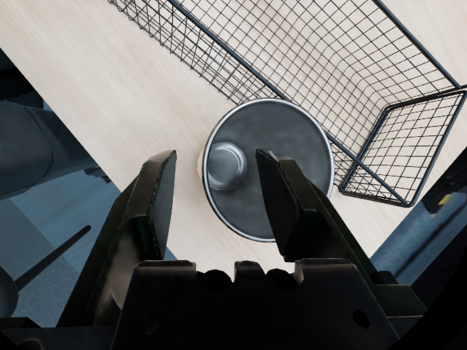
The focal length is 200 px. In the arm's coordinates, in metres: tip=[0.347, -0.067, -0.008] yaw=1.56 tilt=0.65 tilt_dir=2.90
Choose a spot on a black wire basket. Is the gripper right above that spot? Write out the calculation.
Black wire basket: pixel (423, 50)
Going straight down, the gripper lands at: (203, 156)
Error right in the picture: about 0.221 m
Error up in the picture: about 0.111 m
Picture right, in the arm's axes = (cos(yaw), sin(yaw)) = (cos(1.56), sin(1.56)) = (0.011, 1.000)
Picture up, in the arm's axes = (-sin(yaw), cos(yaw)) = (-1.000, 0.011)
Move = error right * picture right + error up * picture up = 0.221 * (0.011, 1.000) + 0.111 * (-1.000, 0.011) = (-0.109, 0.222) m
Goal = tip + move = (0.347, -0.067) + (-0.109, 0.222) = (0.238, 0.155) m
Distance to move = sqrt((-0.109)^2 + 0.222^2) = 0.247 m
Lined up (within 0.02 m)? 0.247 >= 0.02, so no
